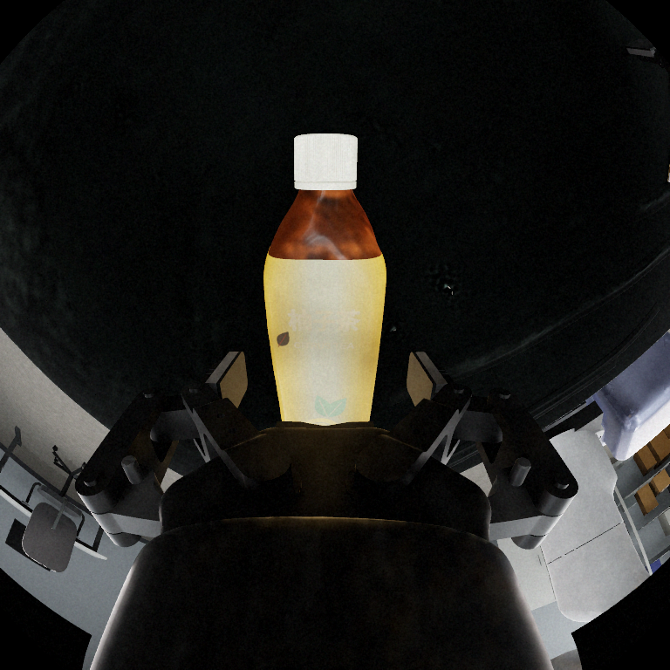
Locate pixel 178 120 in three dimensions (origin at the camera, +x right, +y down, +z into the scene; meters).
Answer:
(-0.091, -0.125, 0.124)

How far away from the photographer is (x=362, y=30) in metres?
0.099

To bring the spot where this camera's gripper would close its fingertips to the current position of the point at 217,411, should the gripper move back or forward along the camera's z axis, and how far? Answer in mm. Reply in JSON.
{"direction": "back", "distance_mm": 73}

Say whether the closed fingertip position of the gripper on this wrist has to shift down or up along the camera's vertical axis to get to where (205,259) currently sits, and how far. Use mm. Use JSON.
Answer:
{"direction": "up", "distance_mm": 65}

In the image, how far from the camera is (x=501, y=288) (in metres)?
0.189

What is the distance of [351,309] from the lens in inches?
5.20

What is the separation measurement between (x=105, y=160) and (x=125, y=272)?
8.4 centimetres

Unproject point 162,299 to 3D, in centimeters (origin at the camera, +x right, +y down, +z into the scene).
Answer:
(-12.6, -2.6, 19.1)

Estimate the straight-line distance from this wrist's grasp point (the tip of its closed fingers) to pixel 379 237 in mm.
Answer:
82

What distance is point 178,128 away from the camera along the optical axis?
12.7 cm

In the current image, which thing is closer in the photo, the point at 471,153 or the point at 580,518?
the point at 471,153

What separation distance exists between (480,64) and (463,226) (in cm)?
10.6

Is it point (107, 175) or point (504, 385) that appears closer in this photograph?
point (107, 175)

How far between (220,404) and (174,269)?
135mm

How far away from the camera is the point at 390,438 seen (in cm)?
7.1

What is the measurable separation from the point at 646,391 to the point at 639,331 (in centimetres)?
20.9

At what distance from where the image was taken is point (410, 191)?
0.154 m

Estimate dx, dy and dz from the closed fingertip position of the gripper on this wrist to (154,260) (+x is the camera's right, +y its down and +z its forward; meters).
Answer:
(-0.120, -0.067, 0.017)

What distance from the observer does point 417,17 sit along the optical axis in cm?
9.1

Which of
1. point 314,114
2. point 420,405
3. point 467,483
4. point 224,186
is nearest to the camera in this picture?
point 467,483

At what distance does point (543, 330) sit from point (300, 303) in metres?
0.208

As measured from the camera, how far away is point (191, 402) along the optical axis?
96mm

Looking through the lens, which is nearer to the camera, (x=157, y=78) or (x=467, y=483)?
(x=467, y=483)

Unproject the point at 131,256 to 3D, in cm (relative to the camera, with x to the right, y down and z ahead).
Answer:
(-14.4, -5.6, 17.1)

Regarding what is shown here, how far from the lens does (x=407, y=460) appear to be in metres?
0.062

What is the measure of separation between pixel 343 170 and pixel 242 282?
4.07 inches

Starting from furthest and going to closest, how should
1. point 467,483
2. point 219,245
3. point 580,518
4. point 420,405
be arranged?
point 580,518, point 219,245, point 420,405, point 467,483
